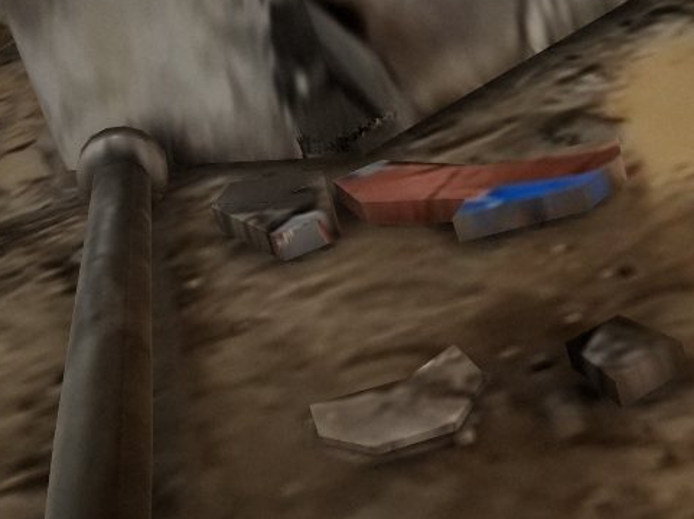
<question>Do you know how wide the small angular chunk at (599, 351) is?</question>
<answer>about 0.015 m</answer>
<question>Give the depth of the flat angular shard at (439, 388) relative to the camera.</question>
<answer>about 0.230 m</answer>
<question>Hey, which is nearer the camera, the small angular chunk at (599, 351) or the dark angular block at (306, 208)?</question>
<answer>the small angular chunk</answer>
